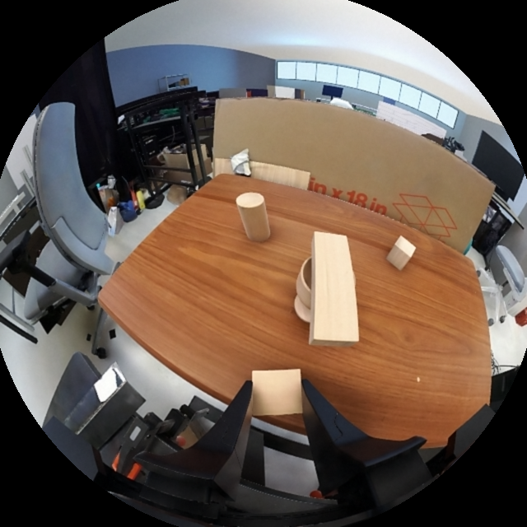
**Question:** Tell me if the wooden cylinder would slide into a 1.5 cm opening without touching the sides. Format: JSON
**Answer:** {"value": false}

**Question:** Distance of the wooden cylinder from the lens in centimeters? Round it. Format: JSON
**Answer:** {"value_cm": 21}

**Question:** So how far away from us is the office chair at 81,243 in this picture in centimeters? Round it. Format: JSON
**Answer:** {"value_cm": 43}

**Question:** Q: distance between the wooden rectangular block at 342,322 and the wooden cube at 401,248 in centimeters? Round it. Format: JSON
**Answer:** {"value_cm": 17}

